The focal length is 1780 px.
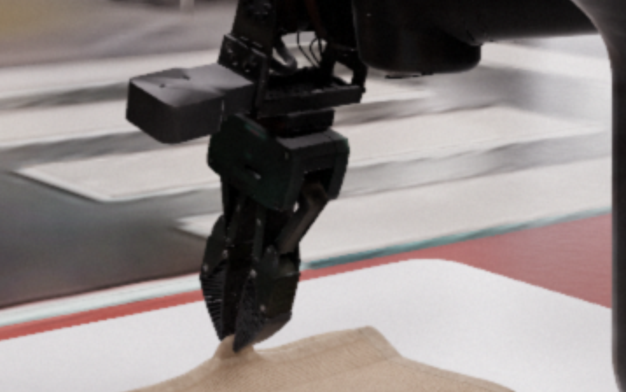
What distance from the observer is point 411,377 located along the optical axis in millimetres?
1315

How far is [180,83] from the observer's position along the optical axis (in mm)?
1114

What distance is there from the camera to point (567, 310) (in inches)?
59.71

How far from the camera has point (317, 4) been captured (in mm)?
1116

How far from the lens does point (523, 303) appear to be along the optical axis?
1.53 m

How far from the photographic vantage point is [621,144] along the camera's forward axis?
0.54m

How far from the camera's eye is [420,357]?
137.6 centimetres

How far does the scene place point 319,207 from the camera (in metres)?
1.19
